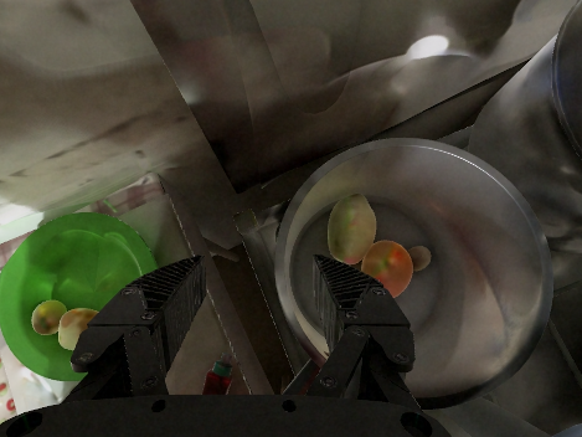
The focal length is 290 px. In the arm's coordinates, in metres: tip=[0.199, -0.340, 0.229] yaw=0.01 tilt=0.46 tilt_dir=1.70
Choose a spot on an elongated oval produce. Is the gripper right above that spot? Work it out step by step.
Elongated oval produce: at (354, 210)
Going straight down, the gripper lands at: (276, 277)
Gap right in the image ≈ 0.081 m
Gap up in the image ≈ 0.063 m
Image right, in the arm's axes = (cos(yaw), sin(yaw)) = (cos(0.01), sin(0.01)) = (1.000, 0.010)
Image up, in the arm's axes = (-sin(yaw), cos(yaw)) = (-0.010, 1.000)
Move = gap right × image right + gap up × image up = 0.081 × (1.000, 0.010) + 0.063 × (-0.010, 1.000) = (0.080, 0.064) m
Target = tip + move = (0.199, -0.340) + (0.080, 0.064) = (0.279, -0.276) m
Distance to move = √(0.080² + 0.064²) = 0.102 m
Lined up (within 0.02 m)? 0.102 ≥ 0.02, so no
